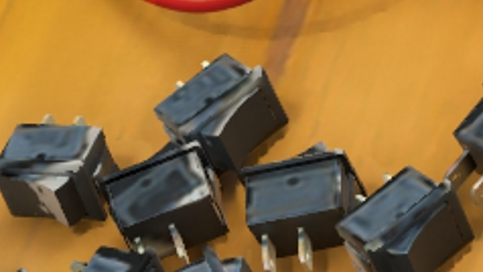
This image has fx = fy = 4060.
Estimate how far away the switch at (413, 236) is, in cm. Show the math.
Actual span: about 1.9 cm
Endpoints: (371, 194), (442, 265)
Apparent span = sqrt((442 - 371)^2 + (265 - 194)^2) = 100 px
Distance from the camera = focal length * actual span / apparent span = 4060 * 1.9 / 100 = 77.1 cm
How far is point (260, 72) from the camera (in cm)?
78.3
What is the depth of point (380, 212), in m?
0.75
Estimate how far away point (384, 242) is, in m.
0.74
